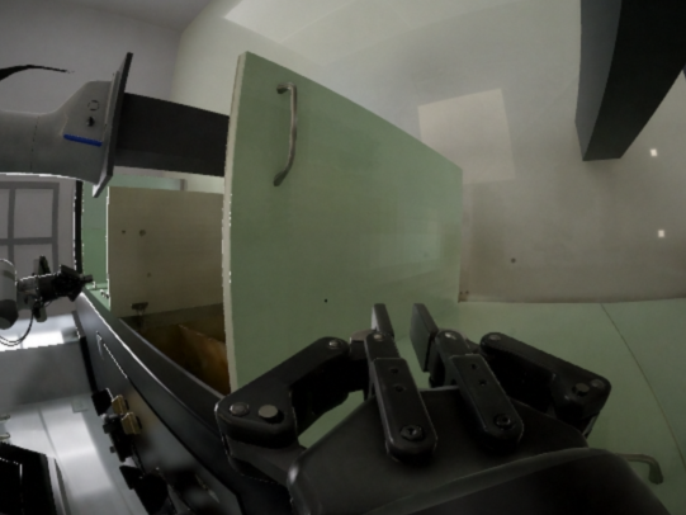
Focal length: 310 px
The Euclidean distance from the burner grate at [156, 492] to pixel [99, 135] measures sixty-one centimetres.
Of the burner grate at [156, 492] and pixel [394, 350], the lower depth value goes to pixel [394, 350].
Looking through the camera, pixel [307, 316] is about thirty-five centimetres away.
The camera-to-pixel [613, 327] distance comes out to forty centimetres.
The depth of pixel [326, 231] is thirty-six centimetres.
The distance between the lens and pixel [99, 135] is thirty-nine centimetres.
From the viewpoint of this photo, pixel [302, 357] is eleven centimetres away.
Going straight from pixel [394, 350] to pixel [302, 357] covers three centimetres.
